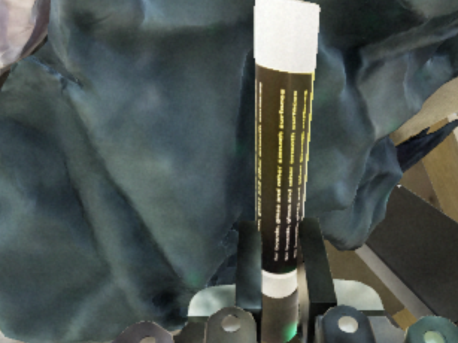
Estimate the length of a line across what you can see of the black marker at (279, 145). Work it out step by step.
Physical span ≈ 1.5 cm
Edge pixels: (255, 145), (308, 145)
Span in pixels = 308 − 255 = 53 px
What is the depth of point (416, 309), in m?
0.377
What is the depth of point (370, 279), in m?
1.040
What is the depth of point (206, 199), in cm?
15.5
